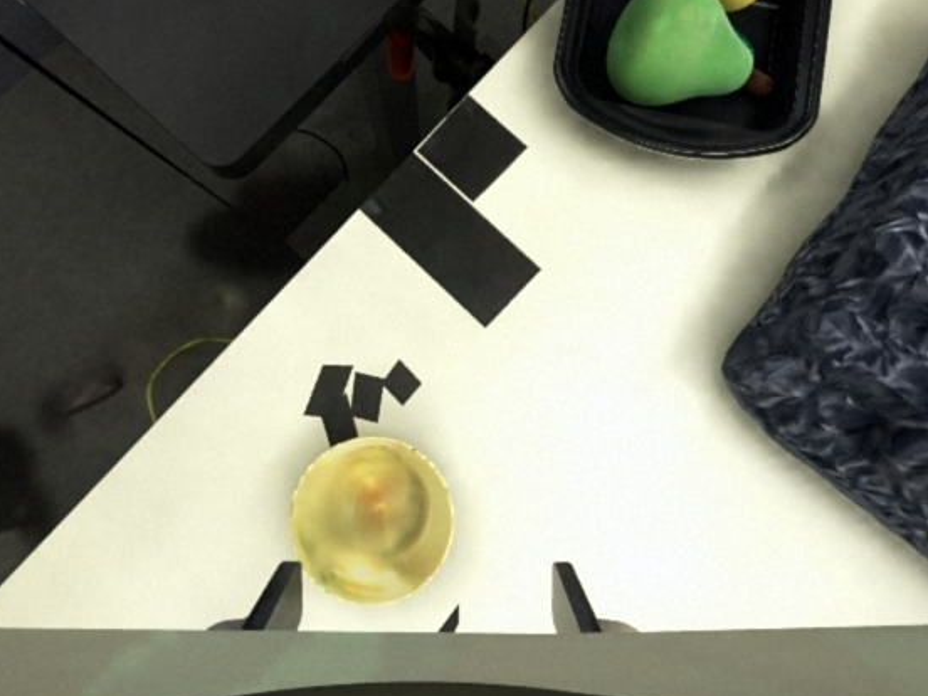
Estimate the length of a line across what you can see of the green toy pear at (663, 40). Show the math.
Real span ≈ 7.2 cm
Edges: (608, 45), (741, 34)
Span in the image = sqrt((741 - 608)^2 + (45 - 34)^2) = 133 px
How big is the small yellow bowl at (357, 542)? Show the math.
Real span ≈ 8.1 cm
Edges: (371, 437), (371, 604)
Span in the image = 604 - 437 = 167 px
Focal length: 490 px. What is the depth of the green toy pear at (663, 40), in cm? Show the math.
Distance from the camera = focal length * real span / span in the image = 490 * 7.2 / 133 = 26.5 cm
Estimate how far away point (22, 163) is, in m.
1.091
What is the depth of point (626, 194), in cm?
30.0
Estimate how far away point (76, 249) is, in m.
1.074
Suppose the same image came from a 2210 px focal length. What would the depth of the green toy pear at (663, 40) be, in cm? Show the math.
Distance from the camera = focal length * real span / span in the image = 2210 * 7.2 / 133 = 119.6 cm
